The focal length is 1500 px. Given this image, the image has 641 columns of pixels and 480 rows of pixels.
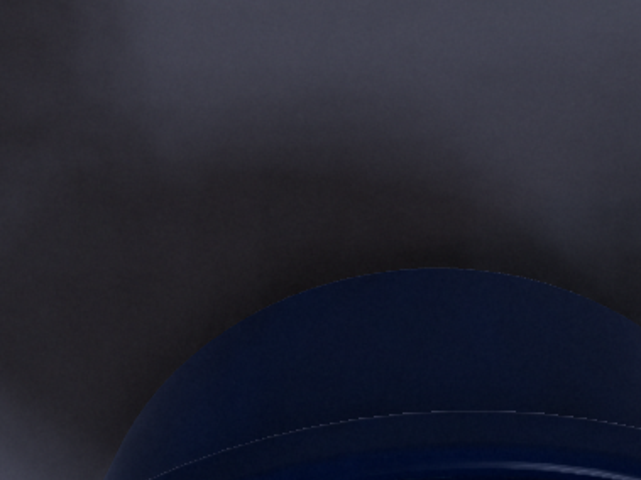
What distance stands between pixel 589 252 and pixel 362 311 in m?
0.039

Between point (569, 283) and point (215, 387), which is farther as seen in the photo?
point (569, 283)

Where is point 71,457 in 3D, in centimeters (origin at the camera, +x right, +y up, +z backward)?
(-2.6, -2.3, -16.1)

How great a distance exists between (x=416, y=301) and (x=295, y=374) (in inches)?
0.54

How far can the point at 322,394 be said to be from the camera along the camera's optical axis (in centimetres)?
10.6

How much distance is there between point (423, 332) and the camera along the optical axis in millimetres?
113

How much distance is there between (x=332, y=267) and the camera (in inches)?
5.95

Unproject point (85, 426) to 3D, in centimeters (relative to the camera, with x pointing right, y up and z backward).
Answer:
(-2.5, -2.0, -16.0)

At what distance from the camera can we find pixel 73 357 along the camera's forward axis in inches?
6.16

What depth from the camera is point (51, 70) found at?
14.4 cm

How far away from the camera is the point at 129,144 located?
147 millimetres

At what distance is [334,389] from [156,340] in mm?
52

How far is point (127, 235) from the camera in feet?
0.495

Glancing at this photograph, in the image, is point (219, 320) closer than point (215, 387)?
No

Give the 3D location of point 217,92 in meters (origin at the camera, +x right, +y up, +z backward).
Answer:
(-0.010, 0.014, -0.144)

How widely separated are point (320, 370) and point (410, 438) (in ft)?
0.088

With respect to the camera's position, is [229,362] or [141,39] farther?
[141,39]

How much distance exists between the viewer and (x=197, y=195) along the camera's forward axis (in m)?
0.149

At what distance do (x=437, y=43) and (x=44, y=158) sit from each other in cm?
4.0

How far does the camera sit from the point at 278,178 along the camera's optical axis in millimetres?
148

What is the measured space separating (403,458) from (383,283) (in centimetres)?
4.3
